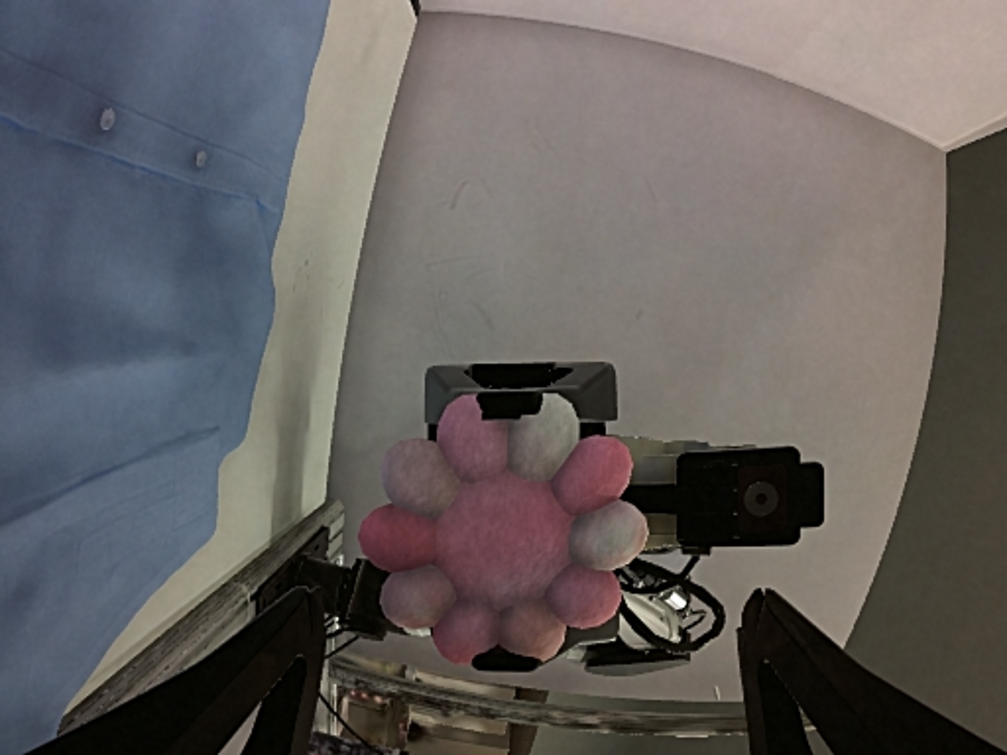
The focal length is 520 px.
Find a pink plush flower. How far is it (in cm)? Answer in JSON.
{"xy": [461, 569], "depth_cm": 10.6}
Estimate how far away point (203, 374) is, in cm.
33.3
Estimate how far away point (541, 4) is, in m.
0.61
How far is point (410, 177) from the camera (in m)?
0.69
